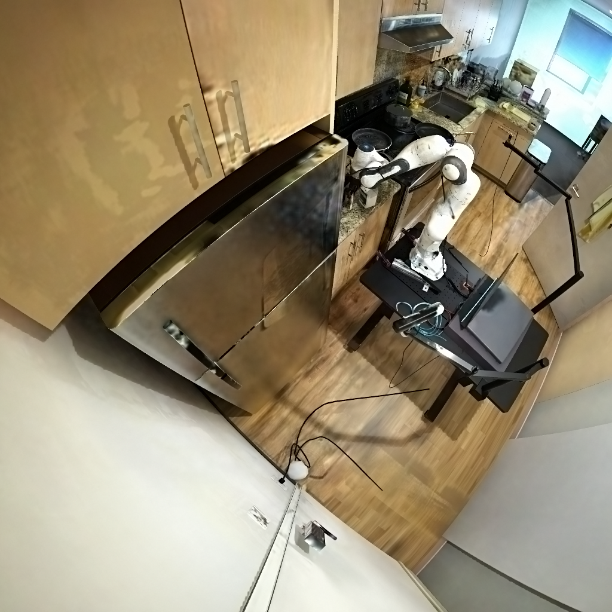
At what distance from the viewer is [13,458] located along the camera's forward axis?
0.737 feet

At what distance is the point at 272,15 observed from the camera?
1.287 feet

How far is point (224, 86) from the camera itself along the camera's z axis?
1.490 ft

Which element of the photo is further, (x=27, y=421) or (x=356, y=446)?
(x=356, y=446)

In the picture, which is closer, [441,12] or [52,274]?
[52,274]

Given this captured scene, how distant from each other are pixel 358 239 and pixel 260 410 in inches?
53.74

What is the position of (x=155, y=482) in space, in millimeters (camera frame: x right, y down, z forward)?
(-311, 364, 515)

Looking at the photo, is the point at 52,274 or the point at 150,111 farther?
the point at 52,274

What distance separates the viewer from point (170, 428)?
89.6cm

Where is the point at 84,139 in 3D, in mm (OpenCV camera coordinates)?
(-327, -245, 329)

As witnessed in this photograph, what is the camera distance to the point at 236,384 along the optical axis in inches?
45.78

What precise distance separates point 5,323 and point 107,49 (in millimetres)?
520

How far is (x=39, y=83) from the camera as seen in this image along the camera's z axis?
216 millimetres

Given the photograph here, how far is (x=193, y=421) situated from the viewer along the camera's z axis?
1232 mm

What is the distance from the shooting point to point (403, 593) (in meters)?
0.908

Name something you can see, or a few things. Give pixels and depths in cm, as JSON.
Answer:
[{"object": "fridge door", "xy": [281, 245], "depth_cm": 83.9}, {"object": "laptop computer", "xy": [499, 334], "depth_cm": 135.6}]

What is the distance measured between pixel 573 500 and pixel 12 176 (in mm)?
2100

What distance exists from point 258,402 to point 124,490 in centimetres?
148.6
